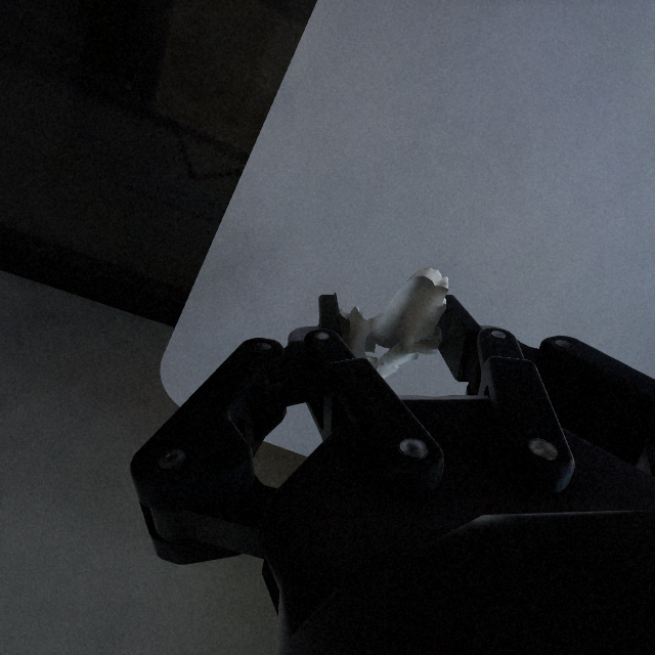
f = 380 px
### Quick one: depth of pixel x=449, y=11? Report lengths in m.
Maybe 0.192 m.

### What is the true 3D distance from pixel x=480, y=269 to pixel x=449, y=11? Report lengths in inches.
They're about 5.5 in apart.

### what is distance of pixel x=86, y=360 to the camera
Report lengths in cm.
About 64.2 cm from the camera.

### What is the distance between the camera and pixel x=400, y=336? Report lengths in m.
Maybe 0.158 m.

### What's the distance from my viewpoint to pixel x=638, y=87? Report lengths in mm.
About 209 mm from the camera.

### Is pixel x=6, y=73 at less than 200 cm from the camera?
Yes

